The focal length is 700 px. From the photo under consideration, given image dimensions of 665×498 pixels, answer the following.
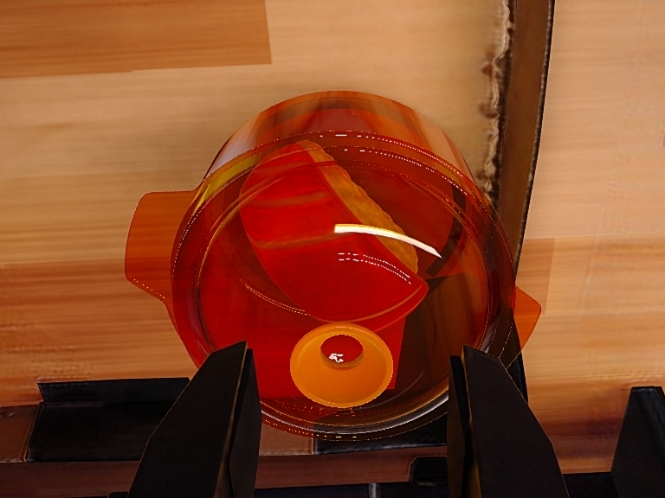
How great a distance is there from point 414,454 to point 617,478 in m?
0.077

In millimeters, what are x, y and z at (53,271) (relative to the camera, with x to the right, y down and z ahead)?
(-86, 7, 221)

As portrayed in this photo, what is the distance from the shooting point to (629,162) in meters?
0.198

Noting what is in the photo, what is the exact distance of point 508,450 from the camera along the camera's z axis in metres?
0.115

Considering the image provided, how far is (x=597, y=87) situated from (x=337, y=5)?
0.073 m

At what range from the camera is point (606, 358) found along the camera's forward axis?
239 millimetres

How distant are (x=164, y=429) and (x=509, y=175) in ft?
0.380

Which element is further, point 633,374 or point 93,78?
point 633,374

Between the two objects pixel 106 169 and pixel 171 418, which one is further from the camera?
pixel 106 169

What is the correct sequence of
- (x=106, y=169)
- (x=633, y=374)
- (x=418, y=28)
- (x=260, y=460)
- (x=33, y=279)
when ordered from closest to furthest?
(x=418, y=28), (x=106, y=169), (x=33, y=279), (x=633, y=374), (x=260, y=460)

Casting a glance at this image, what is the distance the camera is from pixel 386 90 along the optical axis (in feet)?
0.615

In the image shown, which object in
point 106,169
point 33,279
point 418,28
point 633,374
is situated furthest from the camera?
point 633,374

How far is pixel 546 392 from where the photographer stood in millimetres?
248

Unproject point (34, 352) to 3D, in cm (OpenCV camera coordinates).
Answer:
(-9.9, 3.4, 23.9)

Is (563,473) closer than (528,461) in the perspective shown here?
No

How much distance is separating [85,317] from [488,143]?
0.138 meters

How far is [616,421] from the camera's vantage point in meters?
0.256

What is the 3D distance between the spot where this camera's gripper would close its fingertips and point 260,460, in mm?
133

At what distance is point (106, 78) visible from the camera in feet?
0.613

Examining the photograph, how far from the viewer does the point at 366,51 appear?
7.16 inches

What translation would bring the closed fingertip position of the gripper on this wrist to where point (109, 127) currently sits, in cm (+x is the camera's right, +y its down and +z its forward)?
(-6.5, -6.0, 4.4)

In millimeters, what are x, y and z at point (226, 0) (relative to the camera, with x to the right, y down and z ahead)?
(-26, -62, 176)

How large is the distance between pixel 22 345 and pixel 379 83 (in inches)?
5.77

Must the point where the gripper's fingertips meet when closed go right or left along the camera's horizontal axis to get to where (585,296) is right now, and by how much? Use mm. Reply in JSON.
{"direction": "right", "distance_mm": 78}

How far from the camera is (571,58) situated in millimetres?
182

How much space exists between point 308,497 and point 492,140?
0.514ft

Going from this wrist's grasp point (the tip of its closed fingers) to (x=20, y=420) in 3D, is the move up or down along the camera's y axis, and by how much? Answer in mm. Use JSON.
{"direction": "down", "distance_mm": 31}
